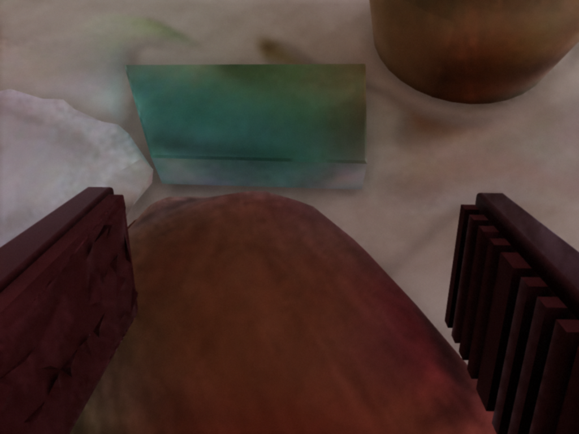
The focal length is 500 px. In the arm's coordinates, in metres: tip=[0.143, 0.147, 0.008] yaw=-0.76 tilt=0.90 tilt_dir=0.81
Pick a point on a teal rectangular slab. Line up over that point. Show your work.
Teal rectangular slab: at (293, 113)
Going straight down, the gripper lands at: (294, 320)
Error right in the picture ≈ -0.002 m
Error up in the picture ≈ 0.091 m
Picture right, in the arm's axes = (cos(yaw), sin(yaw)) = (cos(-0.76), sin(-0.76)) = (0.725, -0.689)
Picture up, in the arm's axes = (-sin(yaw), cos(yaw)) = (0.689, 0.725)
Move = error right × picture right + error up × picture up = -0.002 × (0.725, -0.689) + 0.091 × (0.689, 0.725) = (0.061, 0.067) m
New position = tip + move = (0.143, 0.147) + (0.061, 0.067) = (0.204, 0.214) m
Distance to move = √(0.061² + 0.067²) = 0.091 m
Lined up to begin with (within 0.02 m)? 0.091 ≥ 0.02, so no
